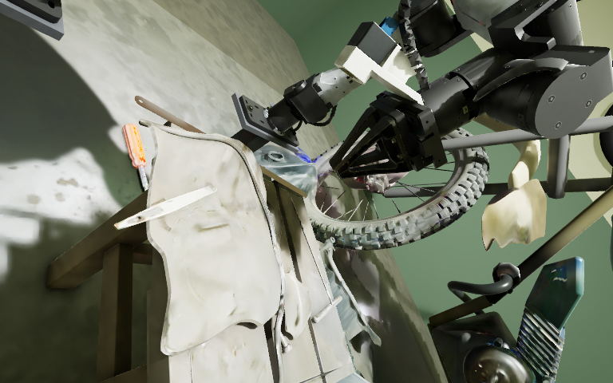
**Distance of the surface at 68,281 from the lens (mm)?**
431 mm

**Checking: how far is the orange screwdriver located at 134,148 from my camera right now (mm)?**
654 mm

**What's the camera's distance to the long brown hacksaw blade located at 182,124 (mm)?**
327 mm

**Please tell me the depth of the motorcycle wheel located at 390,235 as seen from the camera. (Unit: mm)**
850 mm

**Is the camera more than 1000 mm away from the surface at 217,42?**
yes

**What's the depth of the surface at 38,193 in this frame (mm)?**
481 mm

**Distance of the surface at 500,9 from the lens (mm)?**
335 mm

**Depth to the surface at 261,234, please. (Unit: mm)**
321 mm

